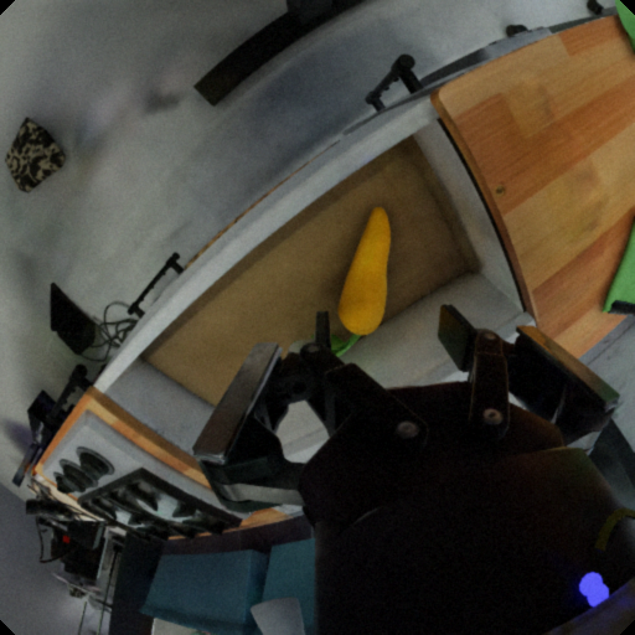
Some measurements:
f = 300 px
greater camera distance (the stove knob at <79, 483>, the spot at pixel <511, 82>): The stove knob at <79, 483>.
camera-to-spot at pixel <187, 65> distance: 48 cm.
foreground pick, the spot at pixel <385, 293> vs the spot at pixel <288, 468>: The spot at pixel <288, 468>.
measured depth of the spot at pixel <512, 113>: 11 cm.
